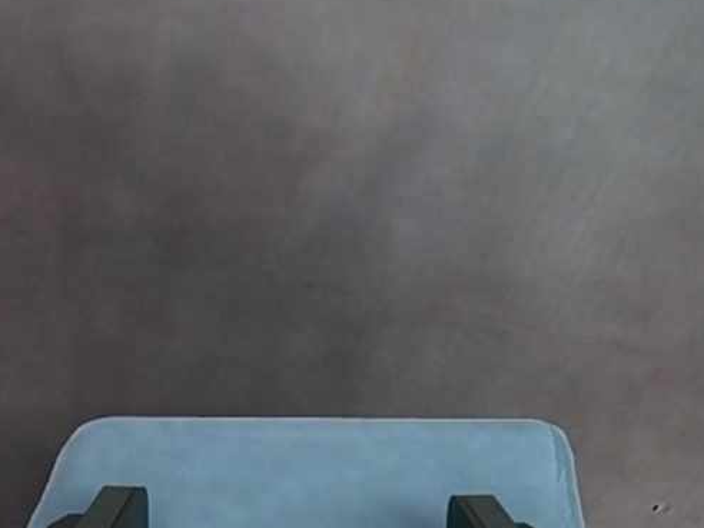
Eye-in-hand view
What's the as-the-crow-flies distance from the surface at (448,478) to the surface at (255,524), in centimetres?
about 3.8 cm
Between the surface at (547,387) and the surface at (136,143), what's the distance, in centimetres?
about 13.6 cm
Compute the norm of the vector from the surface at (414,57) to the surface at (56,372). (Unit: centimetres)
about 13.5 cm
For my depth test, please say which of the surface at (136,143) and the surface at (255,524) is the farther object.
the surface at (136,143)
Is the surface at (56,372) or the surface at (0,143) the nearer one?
the surface at (0,143)
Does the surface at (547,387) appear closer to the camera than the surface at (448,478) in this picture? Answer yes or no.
no
